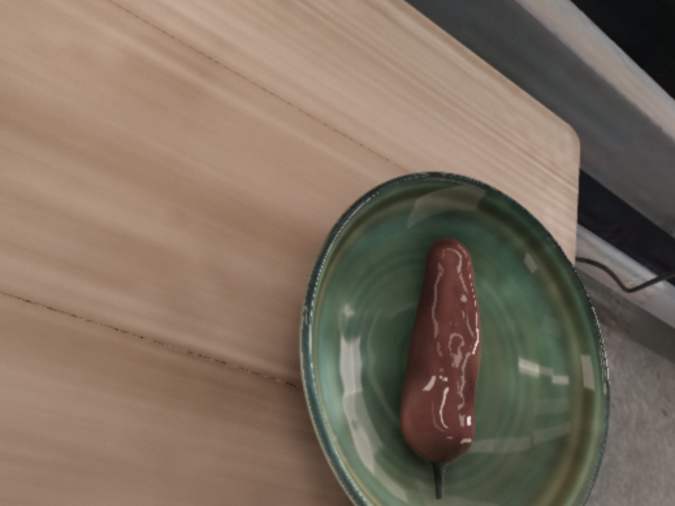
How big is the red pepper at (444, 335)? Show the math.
Actual size: about 12.5 cm
Edges: (433, 470), (452, 239)
Size in pixels = sqrt((452 - 433)^2 + (470 - 239)^2) = 232 px
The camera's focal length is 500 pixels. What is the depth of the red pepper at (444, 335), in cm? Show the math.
Depth = focal length * actual size / size in pixels = 500 * 12.5 / 232 = 26.9 cm
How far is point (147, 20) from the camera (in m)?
0.26
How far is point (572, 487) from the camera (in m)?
0.27
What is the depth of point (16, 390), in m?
0.19
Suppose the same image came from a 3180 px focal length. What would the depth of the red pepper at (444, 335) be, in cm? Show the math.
Depth = focal length * actual size / size in pixels = 3180 * 12.5 / 232 = 171.3 cm
